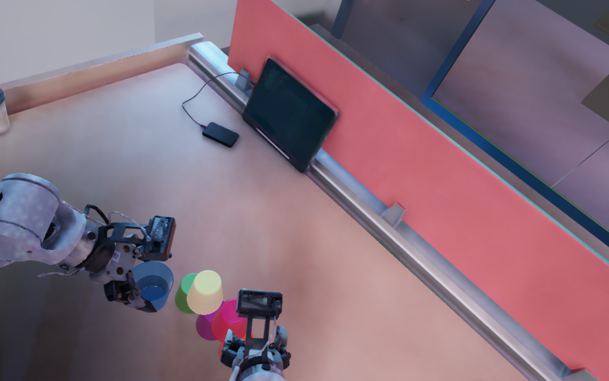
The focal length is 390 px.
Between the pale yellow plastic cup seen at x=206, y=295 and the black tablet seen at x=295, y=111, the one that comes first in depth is the pale yellow plastic cup.
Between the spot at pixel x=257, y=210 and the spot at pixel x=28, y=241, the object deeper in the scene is the spot at pixel x=257, y=210.
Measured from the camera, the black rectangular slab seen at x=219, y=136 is 1.26 m away.
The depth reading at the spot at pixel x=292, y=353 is 0.92 m.
